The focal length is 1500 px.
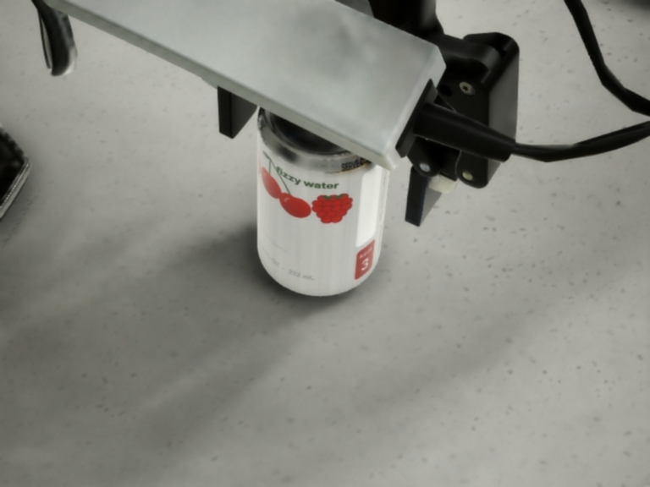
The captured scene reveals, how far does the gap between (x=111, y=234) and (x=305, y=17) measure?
269 millimetres

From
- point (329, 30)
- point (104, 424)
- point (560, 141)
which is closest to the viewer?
point (329, 30)

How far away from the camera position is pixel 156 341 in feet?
2.205

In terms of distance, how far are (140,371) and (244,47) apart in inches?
9.38

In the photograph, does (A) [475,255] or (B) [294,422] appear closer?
(B) [294,422]

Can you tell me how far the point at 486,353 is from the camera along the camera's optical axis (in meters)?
0.675

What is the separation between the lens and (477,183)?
0.581 metres

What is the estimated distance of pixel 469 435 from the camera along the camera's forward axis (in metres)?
0.650

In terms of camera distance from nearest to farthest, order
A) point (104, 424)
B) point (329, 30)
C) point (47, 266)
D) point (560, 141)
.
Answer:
1. point (329, 30)
2. point (104, 424)
3. point (47, 266)
4. point (560, 141)

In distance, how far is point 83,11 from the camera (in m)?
0.476

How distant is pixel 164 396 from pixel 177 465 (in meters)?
0.034

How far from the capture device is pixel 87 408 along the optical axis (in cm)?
65.1

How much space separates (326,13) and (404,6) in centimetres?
7.4

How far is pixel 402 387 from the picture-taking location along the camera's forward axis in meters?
0.663

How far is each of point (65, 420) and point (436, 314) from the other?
0.173 metres

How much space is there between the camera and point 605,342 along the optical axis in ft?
2.233

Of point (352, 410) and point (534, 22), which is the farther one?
point (534, 22)

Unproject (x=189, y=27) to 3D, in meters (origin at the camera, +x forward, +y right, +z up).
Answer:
(0.468, -0.042, 0.067)

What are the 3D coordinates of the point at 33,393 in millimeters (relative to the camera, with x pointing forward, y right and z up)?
(654, -127, -65)

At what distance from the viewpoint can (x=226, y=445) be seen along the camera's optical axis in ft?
2.110

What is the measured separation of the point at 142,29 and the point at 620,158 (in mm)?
342

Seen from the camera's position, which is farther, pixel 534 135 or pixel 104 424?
pixel 534 135

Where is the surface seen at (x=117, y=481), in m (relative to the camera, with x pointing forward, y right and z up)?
(0.631, -0.087, -0.100)
